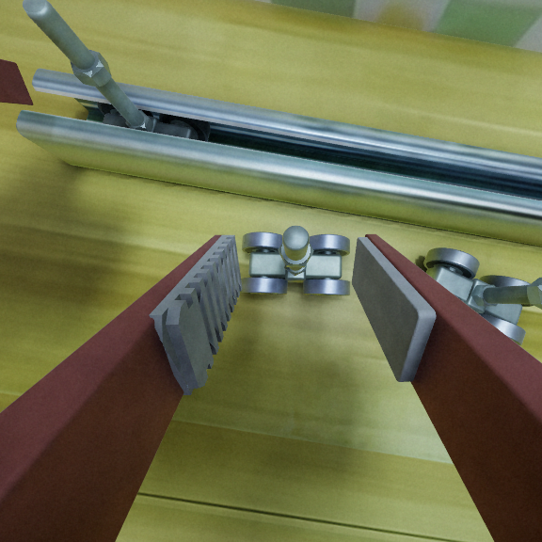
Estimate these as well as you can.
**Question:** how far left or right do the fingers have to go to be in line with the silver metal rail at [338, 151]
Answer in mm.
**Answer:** right: 39 mm

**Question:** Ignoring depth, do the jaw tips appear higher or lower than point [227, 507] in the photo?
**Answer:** higher

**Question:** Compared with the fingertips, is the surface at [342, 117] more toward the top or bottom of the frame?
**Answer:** top

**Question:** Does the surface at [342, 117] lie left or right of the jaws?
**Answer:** right

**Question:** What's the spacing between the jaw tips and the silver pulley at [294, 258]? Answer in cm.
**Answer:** ~2.7 cm

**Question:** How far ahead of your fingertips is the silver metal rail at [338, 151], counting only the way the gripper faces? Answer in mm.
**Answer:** ~145 mm

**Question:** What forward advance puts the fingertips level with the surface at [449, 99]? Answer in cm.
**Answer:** ~18.4 cm

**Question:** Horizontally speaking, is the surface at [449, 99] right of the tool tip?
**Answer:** yes

